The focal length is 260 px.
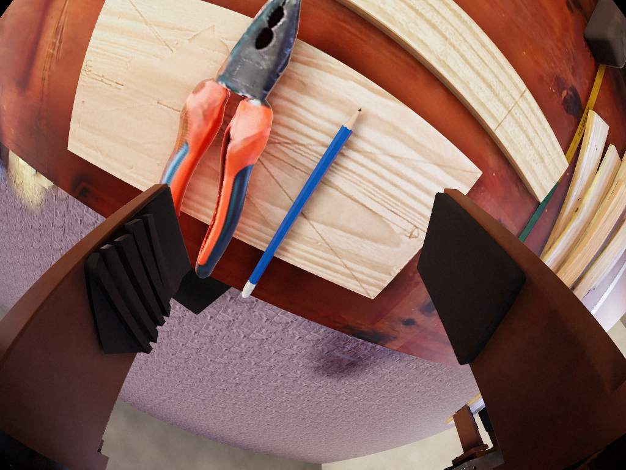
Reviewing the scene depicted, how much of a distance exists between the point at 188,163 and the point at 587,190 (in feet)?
1.24

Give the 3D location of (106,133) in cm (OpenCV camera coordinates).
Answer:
(-15.5, -7.6, 14.3)

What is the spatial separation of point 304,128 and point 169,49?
10.5 cm

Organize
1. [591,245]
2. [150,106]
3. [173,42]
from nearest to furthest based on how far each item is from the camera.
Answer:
[173,42], [150,106], [591,245]

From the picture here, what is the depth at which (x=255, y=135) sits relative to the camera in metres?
0.13

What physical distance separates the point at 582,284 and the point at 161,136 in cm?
55.5

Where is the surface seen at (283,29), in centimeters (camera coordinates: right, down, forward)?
(-1.5, -10.5, 10.5)

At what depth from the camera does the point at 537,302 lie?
29 millimetres

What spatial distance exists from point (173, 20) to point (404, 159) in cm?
17.6

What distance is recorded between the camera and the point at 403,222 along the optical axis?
0.605 feet

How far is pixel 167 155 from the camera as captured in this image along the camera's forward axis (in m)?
0.16

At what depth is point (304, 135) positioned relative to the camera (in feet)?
0.50

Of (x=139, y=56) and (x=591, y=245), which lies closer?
(x=139, y=56)

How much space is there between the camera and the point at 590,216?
18.2 cm

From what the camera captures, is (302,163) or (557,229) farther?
(557,229)

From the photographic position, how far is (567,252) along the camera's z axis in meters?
0.21

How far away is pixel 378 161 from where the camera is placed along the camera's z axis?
0.16m
